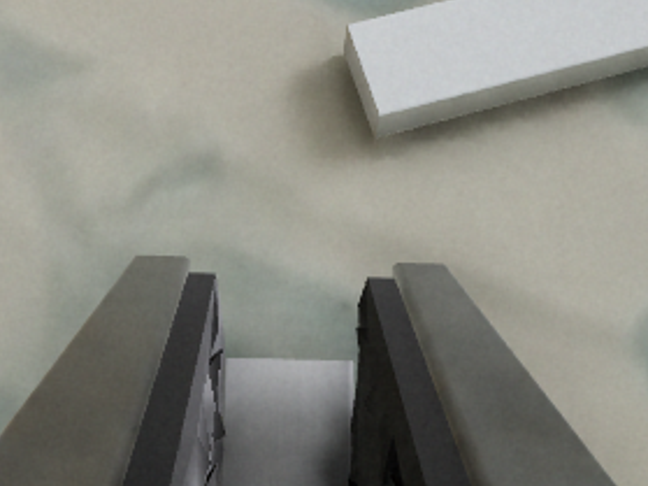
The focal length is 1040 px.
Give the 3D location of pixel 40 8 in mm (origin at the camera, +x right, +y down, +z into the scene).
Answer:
(-29, -23, 108)

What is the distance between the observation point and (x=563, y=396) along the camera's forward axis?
0.096 m

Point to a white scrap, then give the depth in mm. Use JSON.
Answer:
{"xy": [572, 17], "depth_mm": 105}

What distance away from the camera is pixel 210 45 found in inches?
4.22

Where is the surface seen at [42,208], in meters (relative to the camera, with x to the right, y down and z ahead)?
(-0.027, -0.003, 0.100)

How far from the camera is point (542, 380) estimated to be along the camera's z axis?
0.097 m

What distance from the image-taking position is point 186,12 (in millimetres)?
108

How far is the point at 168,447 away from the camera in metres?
0.046

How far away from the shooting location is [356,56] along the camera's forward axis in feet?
0.337

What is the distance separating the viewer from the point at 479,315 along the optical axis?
0.064 m

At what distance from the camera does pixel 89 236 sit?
99 millimetres
